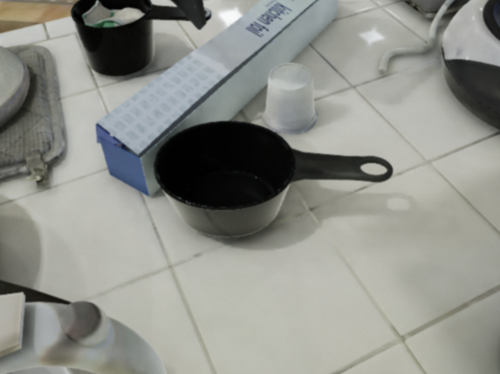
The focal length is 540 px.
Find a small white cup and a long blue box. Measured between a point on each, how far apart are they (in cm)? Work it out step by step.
Small white cup: pixel (289, 98), depth ≈ 45.2 cm
Long blue box: pixel (154, 119), depth ≈ 41.5 cm
Difference across the image ≈ 10.8 cm
Depth difference = 45.2 − 41.5 = 3.7 cm
Total distance = √(difference across the image² + depth difference²) = √(10.8² + 3.7²) = 11.4 cm
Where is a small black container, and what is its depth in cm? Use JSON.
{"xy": [127, 44], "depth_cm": 51.3}
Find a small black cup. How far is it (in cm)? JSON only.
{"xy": [227, 194], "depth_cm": 42.0}
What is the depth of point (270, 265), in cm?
37.5
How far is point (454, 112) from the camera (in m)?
0.490
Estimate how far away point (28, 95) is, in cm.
50.4
